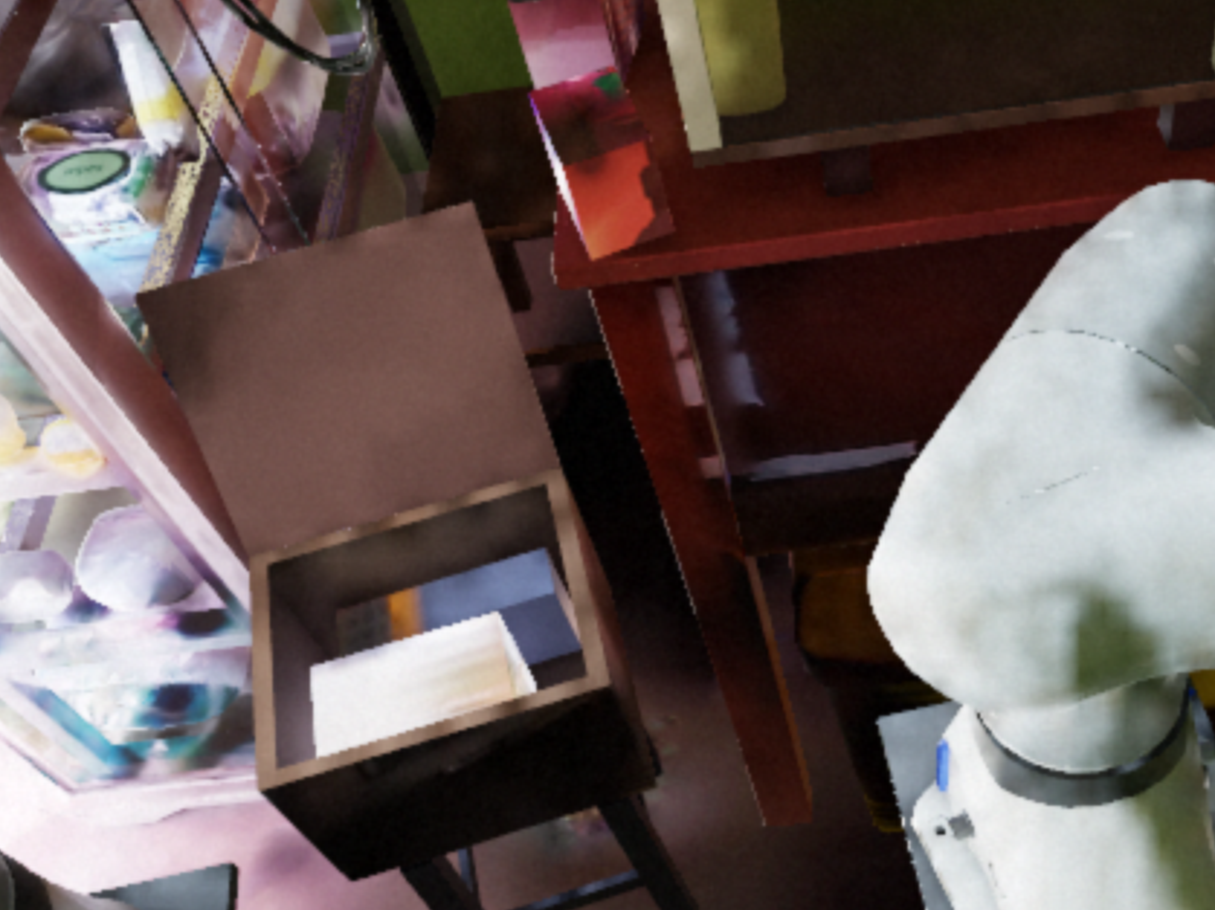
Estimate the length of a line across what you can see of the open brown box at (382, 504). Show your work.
Actual span ≈ 44.4 cm
Endpoints: (313, 247), (475, 843)
Span in the image = √((475 - 313)² + (843 - 247)²) = 618 px
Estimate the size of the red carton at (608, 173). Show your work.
Actual span ≈ 9.2 cm
Endpoints: (577, 75), (632, 246)
Span in the image = √((632 - 577)² + (246 - 75)²) = 180 px
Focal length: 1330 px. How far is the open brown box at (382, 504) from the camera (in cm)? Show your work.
Depth = focal length × actual span / span in the image = 1330 × 44.4 / 618 = 95.6 cm
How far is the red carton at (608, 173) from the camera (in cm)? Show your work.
Depth = focal length × actual span / span in the image = 1330 × 9.2 / 180 = 68.0 cm
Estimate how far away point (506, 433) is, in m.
0.99
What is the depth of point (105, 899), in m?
0.82
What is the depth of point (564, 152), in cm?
65.8
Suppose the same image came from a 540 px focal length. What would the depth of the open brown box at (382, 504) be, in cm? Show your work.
Depth = focal length × actual span / span in the image = 540 × 44.4 / 618 = 38.8 cm
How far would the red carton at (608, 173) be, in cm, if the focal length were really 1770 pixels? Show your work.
Depth = focal length × actual span / span in the image = 1770 × 9.2 / 180 = 90.5 cm
